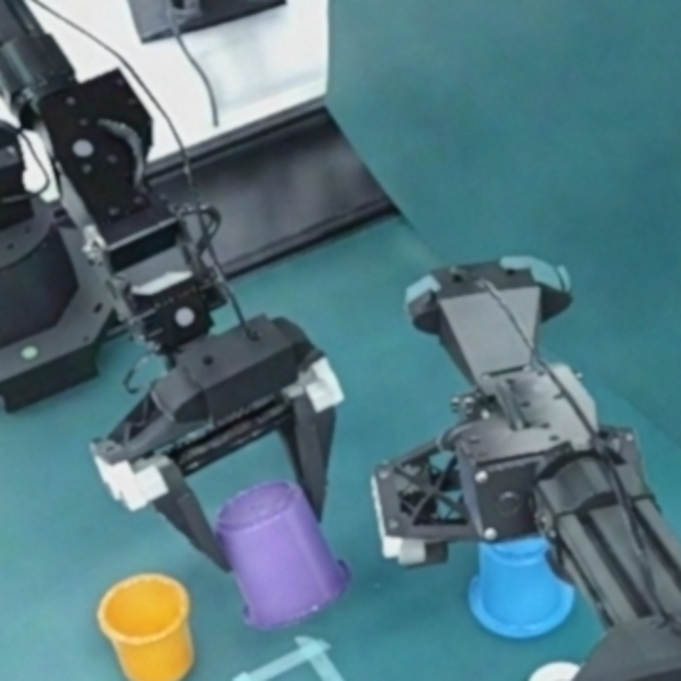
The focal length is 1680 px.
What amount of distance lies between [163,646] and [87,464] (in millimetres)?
252

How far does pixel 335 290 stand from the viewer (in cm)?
148.2

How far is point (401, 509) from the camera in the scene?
0.922 meters

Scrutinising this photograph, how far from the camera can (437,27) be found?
4.751ft

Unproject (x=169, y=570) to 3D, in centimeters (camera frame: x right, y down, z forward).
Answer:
(-12.7, 17.1, 125.2)

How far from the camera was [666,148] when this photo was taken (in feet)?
3.992

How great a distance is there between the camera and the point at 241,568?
41.16 inches

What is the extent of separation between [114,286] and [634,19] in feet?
1.440

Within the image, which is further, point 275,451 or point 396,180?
point 396,180

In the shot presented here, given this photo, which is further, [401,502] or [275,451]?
[275,451]

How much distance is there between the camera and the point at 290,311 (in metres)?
1.467

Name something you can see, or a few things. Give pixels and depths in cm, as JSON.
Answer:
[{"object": "purple cup", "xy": [263, 526], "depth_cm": 103.0}, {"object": "orange cup", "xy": [159, 606], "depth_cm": 117.7}]

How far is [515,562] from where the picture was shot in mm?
1132

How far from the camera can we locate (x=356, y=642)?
1181mm

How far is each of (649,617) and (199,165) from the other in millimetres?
1108

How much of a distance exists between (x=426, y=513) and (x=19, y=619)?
1.382ft

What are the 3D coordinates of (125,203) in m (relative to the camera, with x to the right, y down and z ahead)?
(-0.124, -0.079, 1.001)
